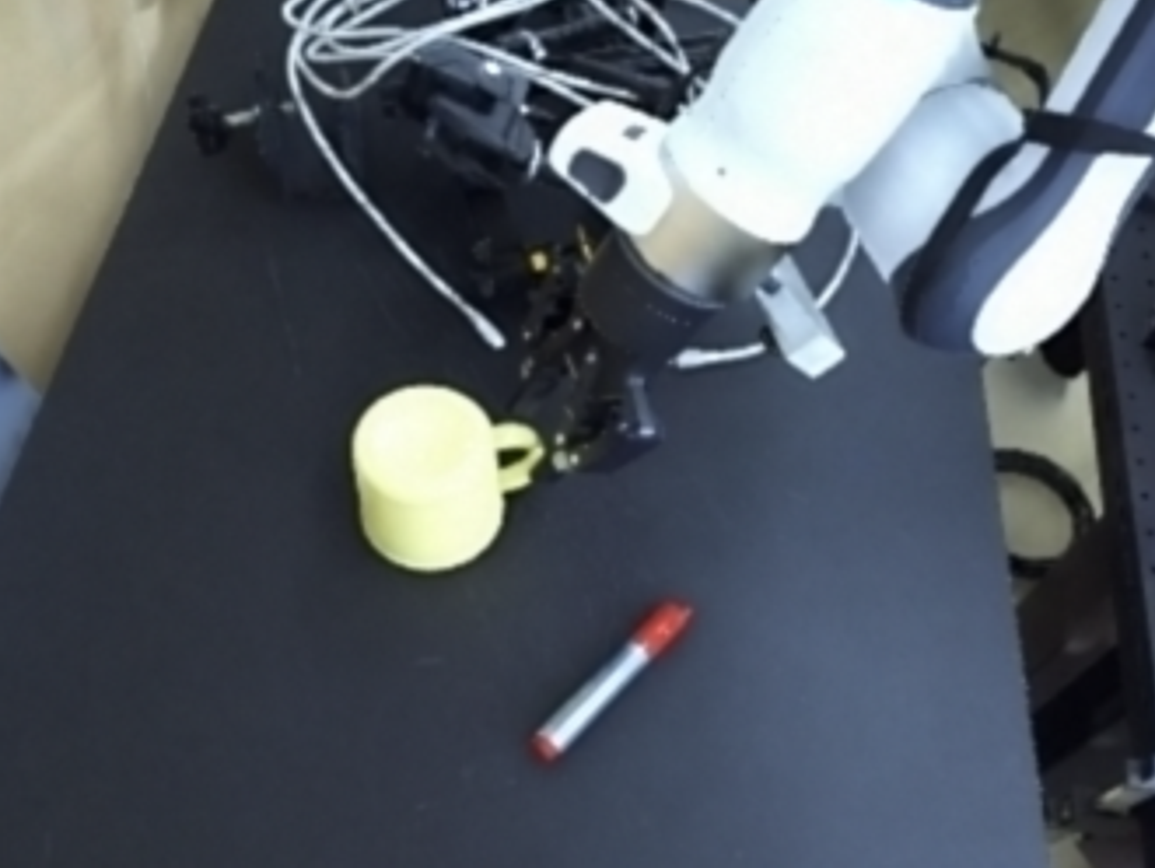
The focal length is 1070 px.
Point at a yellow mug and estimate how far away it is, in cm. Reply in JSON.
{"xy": [407, 512], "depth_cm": 65.3}
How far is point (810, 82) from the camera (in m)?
0.470
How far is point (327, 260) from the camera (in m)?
0.843
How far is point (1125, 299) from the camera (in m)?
0.865
